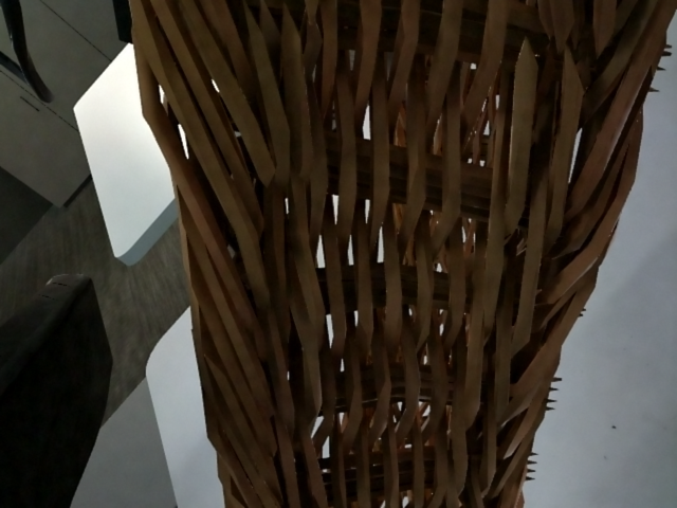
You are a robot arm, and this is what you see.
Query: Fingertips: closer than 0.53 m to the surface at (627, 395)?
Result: yes
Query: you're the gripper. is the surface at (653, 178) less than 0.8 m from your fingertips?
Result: yes
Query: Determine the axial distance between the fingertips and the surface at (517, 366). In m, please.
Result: 0.008
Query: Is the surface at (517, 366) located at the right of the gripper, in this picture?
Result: yes
